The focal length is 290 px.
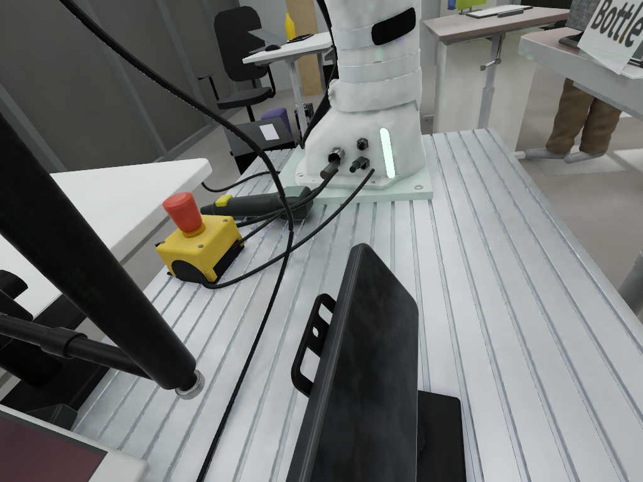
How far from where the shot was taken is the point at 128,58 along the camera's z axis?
124 mm

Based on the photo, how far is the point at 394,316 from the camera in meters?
0.179

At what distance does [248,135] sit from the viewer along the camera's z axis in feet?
4.502

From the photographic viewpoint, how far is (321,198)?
447mm

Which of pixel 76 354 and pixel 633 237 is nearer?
pixel 76 354

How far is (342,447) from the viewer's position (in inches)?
4.36

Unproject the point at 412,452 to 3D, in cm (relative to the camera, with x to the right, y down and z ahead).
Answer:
(4.4, 10.4, 14.2)

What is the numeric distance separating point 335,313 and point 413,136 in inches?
14.42

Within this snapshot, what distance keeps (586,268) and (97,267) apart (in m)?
0.382

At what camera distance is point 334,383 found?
120mm

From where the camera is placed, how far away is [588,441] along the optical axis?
17.9 cm

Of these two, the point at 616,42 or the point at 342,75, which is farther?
the point at 342,75

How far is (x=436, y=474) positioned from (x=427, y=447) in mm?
14

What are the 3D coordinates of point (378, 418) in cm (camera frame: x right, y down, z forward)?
(2.6, 8.1, 13.3)

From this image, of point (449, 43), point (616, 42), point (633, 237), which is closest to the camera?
point (616, 42)

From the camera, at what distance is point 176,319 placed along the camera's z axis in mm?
321

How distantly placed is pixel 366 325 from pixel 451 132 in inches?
22.17
